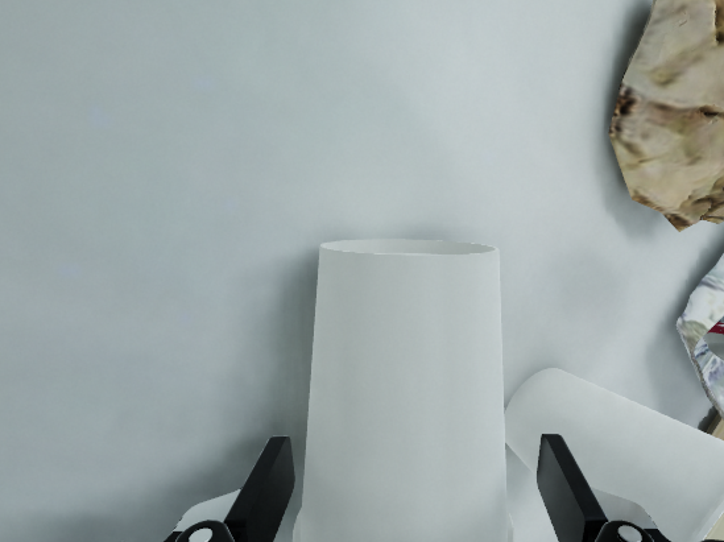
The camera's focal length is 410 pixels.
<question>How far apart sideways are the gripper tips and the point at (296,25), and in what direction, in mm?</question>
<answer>It's 34 mm to the left.</answer>
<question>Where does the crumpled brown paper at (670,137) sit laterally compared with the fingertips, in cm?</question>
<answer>Roughly 10.7 cm to the right for the crumpled brown paper at (670,137).</answer>
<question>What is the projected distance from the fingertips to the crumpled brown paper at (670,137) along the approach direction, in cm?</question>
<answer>5.7 cm ahead.</answer>
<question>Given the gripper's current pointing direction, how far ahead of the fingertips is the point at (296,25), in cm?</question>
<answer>About 0.6 cm, forward only.</answer>
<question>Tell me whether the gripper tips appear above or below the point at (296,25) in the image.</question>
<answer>The gripper tips appear below the point at (296,25) in the image.</answer>
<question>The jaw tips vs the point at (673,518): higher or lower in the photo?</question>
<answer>In the photo, the jaw tips appear higher than the point at (673,518).</answer>
